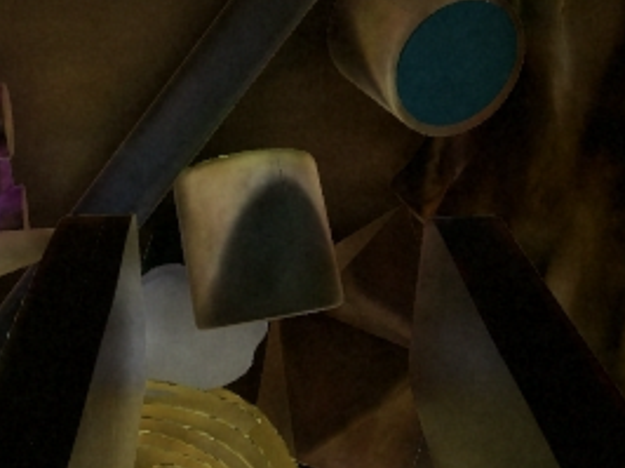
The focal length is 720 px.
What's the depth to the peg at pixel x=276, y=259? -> The peg at pixel x=276, y=259 appears at a camera distance of 3.2 inches.
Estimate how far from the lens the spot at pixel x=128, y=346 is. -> The spot at pixel x=128, y=346 lies at roughly 2.5 inches from the camera.
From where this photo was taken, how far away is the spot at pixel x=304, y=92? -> In camera coordinates, the spot at pixel x=304, y=92 has a depth of 4.0 inches.
